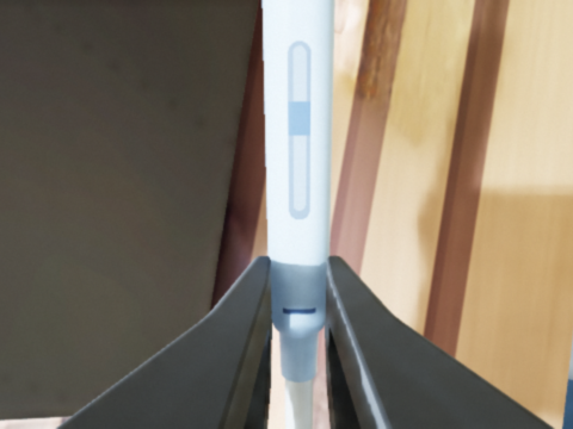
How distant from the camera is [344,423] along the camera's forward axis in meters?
0.105

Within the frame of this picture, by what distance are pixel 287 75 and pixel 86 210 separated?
0.084m

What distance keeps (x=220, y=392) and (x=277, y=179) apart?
0.167ft

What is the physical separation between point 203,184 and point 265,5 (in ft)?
0.292

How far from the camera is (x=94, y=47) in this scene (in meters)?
0.161

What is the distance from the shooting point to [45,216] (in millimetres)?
156

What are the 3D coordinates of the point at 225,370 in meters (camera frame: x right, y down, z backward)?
(-0.007, 0.018, -0.071)

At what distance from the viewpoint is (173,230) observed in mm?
177

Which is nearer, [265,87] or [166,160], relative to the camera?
[265,87]

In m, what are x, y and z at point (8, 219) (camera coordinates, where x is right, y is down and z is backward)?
(-0.068, 0.001, -0.151)

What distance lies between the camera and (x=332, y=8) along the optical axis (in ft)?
0.328

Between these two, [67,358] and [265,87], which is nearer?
[265,87]

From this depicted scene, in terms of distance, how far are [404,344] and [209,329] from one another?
0.026 m

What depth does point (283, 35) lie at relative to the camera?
99 mm

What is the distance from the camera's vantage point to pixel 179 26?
17.5 cm

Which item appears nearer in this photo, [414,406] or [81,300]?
[414,406]

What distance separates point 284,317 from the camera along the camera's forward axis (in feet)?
0.394
